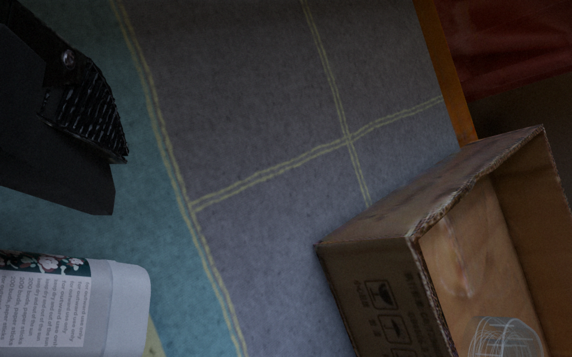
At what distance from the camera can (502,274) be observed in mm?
483

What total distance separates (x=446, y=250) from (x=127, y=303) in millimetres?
300

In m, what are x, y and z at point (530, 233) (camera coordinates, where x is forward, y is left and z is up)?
(0.496, -0.234, -0.052)

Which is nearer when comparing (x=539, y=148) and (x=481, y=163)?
(x=481, y=163)

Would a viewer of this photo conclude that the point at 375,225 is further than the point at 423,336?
Yes

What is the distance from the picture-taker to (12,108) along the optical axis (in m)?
0.12

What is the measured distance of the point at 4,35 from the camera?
11.3 centimetres

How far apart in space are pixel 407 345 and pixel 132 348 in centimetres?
18.7

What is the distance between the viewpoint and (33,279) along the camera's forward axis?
0.17 m

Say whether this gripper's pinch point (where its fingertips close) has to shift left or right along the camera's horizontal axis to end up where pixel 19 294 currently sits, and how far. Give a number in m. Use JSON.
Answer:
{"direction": "left", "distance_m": 0.019}

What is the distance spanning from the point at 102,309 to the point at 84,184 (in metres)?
0.05

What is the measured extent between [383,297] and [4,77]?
255 millimetres

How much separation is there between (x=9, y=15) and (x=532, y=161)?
456mm

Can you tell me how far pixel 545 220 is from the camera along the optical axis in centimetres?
48.3

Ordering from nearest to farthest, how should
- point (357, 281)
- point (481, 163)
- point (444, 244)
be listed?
point (357, 281) < point (481, 163) < point (444, 244)

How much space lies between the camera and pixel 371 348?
34.0 centimetres

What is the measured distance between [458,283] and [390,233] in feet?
0.51

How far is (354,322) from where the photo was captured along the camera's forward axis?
34.2 cm

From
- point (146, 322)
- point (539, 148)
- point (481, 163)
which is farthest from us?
point (539, 148)

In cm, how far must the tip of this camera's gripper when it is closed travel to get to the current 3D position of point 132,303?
1.0

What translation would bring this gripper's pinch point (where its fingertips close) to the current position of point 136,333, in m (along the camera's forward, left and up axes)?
(0.001, -0.012, -0.009)

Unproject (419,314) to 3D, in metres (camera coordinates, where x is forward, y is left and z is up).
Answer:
(0.302, -0.078, -0.079)

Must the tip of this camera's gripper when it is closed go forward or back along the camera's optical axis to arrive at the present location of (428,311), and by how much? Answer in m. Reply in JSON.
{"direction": "forward", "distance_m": 0.108}

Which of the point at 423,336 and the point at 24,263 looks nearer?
the point at 24,263

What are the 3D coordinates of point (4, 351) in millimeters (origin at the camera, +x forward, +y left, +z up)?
(161, 87, -54)

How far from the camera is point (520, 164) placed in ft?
1.57

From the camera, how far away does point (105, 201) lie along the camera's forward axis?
0.18 m
